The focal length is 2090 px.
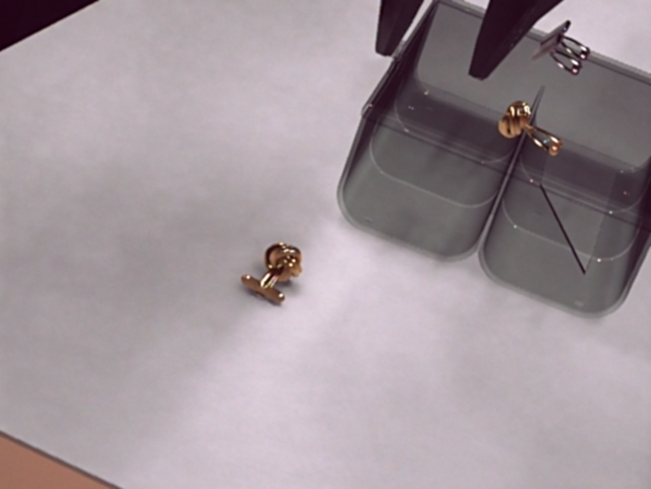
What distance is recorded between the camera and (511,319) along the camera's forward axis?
0.797 metres

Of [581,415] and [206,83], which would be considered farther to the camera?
[206,83]

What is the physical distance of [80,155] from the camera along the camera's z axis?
0.803 metres

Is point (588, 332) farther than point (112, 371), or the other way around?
point (588, 332)

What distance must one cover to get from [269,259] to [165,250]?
0.124 feet

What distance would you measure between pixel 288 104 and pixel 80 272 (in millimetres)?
224

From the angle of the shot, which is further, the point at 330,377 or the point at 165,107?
the point at 165,107

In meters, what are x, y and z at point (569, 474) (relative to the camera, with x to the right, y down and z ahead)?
(0.082, 0.077, 0.703)

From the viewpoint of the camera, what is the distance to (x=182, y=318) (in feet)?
2.339

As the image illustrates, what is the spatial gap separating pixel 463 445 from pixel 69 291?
142 millimetres

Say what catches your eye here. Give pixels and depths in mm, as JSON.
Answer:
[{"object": "silver cufflink", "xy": [546, 48], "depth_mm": 907}, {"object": "bronze cufflink", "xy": [277, 265], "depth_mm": 757}]

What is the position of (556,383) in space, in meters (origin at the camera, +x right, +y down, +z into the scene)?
(0.084, 0.051, 0.761)

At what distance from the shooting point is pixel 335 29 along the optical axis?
1.030 metres

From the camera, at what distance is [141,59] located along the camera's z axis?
91.2 centimetres

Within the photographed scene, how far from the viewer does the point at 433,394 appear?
0.722 m

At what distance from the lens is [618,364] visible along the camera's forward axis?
31.20 inches

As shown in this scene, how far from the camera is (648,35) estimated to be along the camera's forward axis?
1196mm

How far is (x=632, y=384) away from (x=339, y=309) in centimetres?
11.6
